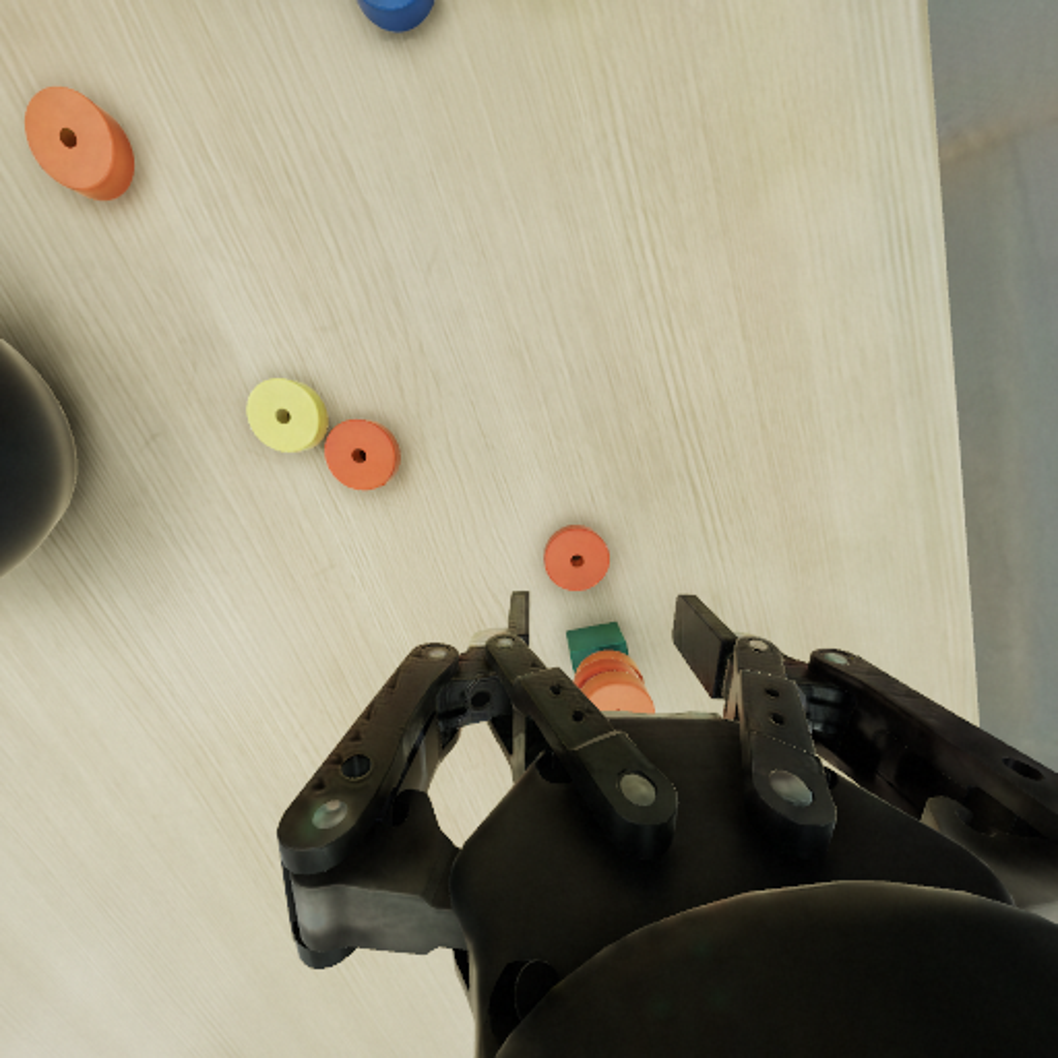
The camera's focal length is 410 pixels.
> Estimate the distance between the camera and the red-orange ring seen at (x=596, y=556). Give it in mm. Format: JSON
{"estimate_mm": 222}
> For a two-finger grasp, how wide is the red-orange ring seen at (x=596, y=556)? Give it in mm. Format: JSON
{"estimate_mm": 36}
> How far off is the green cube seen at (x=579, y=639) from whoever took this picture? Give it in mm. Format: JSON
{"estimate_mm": 232}
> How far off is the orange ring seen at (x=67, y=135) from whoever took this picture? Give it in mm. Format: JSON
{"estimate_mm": 175}
